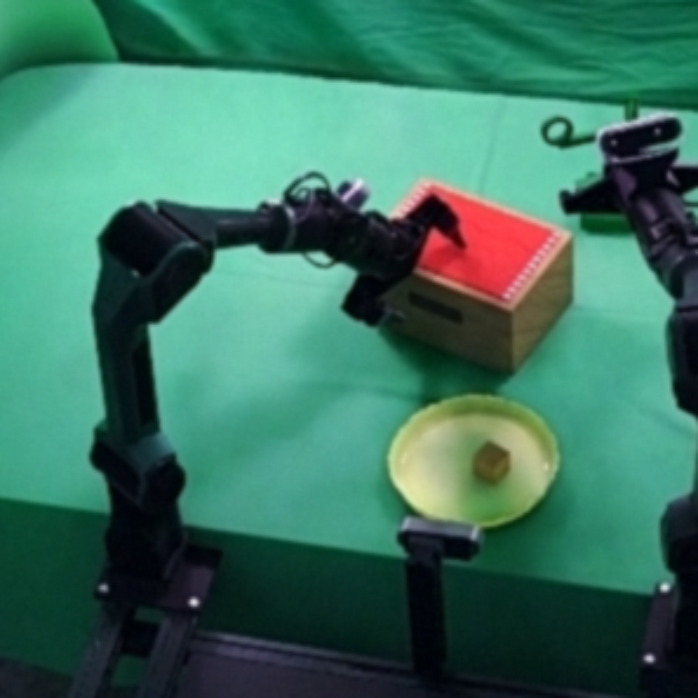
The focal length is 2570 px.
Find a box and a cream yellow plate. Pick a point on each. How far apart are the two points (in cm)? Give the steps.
Box: at (525, 316), depth ≈ 286.9 cm
Cream yellow plate: at (419, 478), depth ≈ 282.8 cm
Offset in the image plane ≈ 21.9 cm
Depth offset = 286.9 − 282.8 = 4.1 cm
Distance = √(offset in the image plane² + depth offset²) = √(21.9² + 4.1²) = 22.3 cm
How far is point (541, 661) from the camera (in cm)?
282.7
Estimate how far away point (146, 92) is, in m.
3.292
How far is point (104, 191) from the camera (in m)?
3.181
